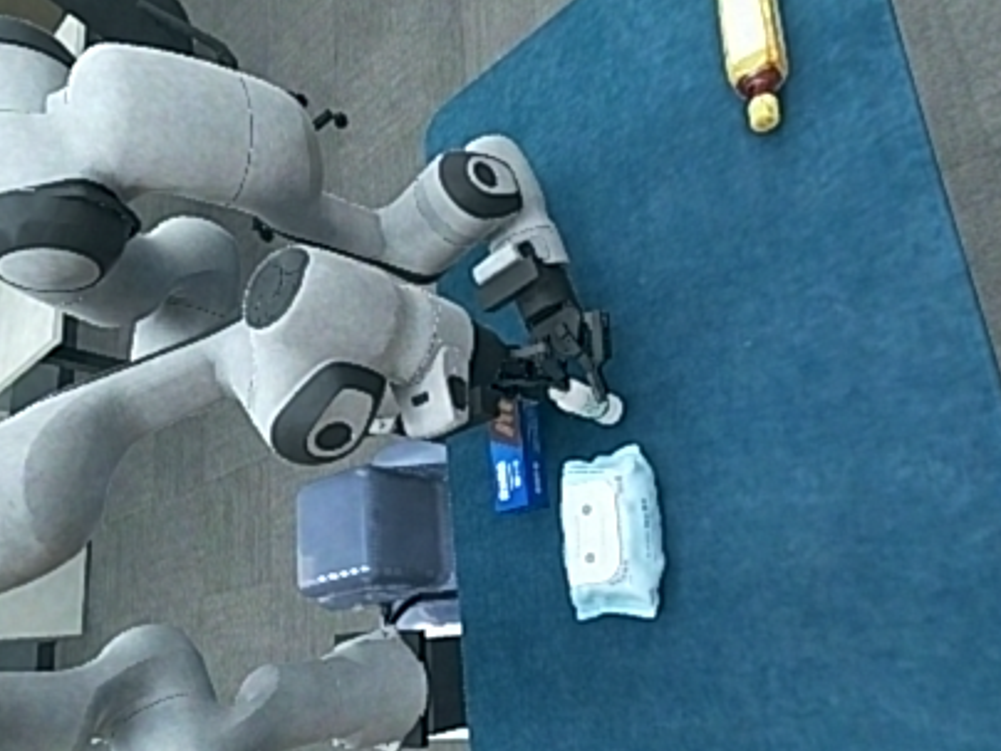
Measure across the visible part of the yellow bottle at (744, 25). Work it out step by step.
Real span ≈ 6.5 cm
Endpoints: (721, 29), (780, 19)
Apparent span = sqrt((780 - 721)^2 + (29 - 19)^2) = 60 px
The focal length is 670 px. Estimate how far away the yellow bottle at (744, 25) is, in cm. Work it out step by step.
Distance = focal length * real span / apparent span = 670 * 6.5 / 60 = 72.6 cm
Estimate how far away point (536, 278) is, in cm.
75.4
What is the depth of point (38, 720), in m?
0.608
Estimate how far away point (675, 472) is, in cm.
80.8
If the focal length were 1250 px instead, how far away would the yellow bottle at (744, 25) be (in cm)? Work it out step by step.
Distance = focal length * real span / apparent span = 1250 * 6.5 / 60 = 135.4 cm
